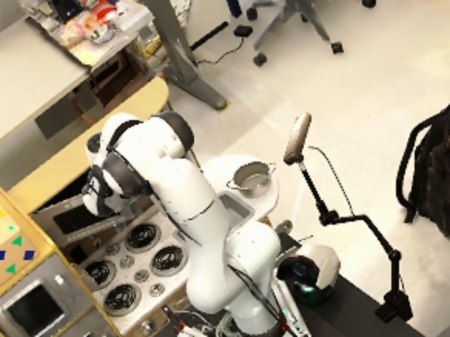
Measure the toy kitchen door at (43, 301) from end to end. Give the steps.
Actual size ≈ 24.8 cm
Opposite edges: (4, 333), (73, 278)
Size in pixels = √((73 - 4)² + (333 - 278)²) = 88 px
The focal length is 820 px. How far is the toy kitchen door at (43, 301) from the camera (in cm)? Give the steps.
Depth = focal length · actual size / size in pixels = 820 · 24.8 / 88 = 231.1 cm
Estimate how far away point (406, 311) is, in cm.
212.6
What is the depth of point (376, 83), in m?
3.779
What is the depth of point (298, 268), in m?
2.179
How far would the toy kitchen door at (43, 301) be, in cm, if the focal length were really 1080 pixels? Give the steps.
Depth = focal length · actual size / size in pixels = 1080 · 24.8 / 88 = 304.4 cm
